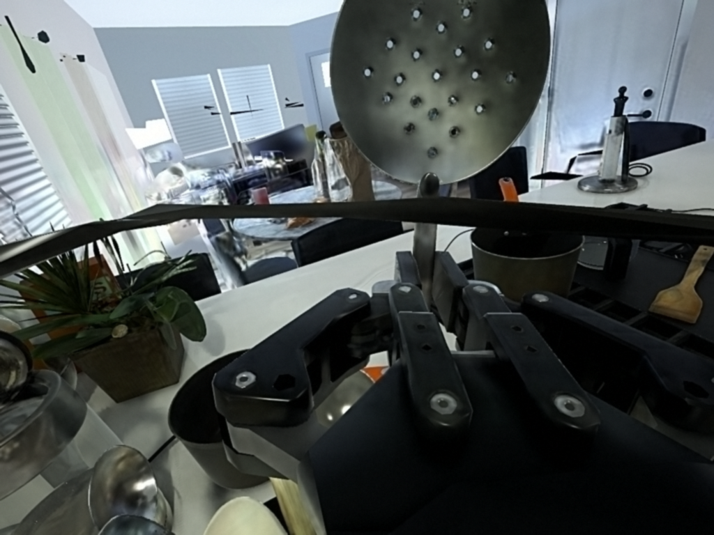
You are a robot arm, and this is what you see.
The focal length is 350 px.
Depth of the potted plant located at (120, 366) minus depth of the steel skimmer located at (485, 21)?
I'd say 494 millimeters.
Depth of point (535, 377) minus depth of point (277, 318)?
I'd say -752 millimeters.
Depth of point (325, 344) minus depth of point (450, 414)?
I'd say 37 millimeters.
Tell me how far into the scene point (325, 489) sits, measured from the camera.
Point (325, 489) sits about 63 millimeters away.
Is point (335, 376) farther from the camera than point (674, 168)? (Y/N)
N
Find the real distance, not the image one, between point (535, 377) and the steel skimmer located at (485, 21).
Close to 126 millimeters.
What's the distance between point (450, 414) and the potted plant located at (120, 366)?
roughly 719 millimeters
